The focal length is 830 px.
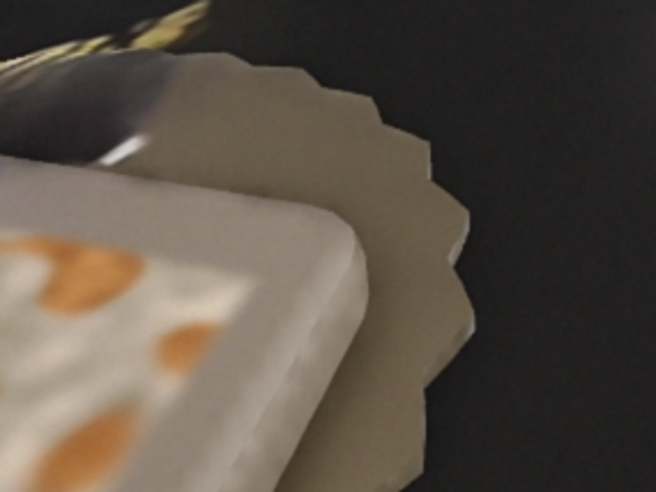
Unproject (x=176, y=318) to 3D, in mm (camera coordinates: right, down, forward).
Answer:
(-16, 7, 88)

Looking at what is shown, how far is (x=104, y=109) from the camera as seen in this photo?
16.0 cm

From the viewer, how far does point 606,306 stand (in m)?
0.105

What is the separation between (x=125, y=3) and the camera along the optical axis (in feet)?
0.765

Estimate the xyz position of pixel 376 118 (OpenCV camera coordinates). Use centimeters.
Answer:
(0.9, -2.3, 14.8)

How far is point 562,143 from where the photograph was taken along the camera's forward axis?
0.139 metres

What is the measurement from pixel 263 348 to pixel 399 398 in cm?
1.8

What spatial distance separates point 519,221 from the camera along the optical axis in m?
0.122

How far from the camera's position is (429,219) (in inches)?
4.66

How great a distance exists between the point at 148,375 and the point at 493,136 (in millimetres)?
84

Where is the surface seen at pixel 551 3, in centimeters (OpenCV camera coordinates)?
(5.5, -6.0, 19.5)

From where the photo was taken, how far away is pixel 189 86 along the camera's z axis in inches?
6.48

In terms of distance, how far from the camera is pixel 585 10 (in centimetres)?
18.9

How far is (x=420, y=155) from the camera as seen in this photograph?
5.31 inches
